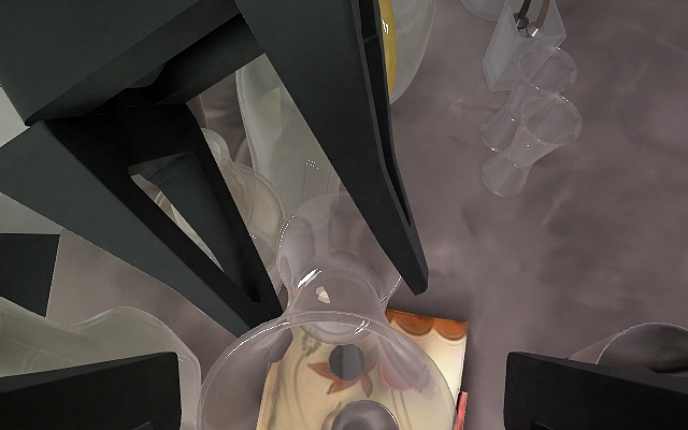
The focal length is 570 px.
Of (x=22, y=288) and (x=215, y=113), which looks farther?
(x=22, y=288)

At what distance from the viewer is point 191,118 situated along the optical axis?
17.3 centimetres

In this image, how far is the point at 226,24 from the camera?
0.488 feet

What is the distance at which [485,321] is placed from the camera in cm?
48.4

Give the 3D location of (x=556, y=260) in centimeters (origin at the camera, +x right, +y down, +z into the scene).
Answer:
(19.0, 4.1, 51.1)

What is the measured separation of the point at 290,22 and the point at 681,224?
1.788ft

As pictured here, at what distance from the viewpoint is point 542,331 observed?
19.13 inches

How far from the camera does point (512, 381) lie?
10.1cm

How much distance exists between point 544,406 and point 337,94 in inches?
2.54

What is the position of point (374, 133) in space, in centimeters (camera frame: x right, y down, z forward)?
(0.6, -1.6, 11.4)

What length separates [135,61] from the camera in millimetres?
114

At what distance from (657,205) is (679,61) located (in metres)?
0.179

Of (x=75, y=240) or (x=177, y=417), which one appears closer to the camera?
(x=177, y=417)

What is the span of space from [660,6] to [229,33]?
643mm

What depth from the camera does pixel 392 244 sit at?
12.6 centimetres

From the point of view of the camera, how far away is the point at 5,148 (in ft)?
0.372

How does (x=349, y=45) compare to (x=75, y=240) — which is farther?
(x=75, y=240)
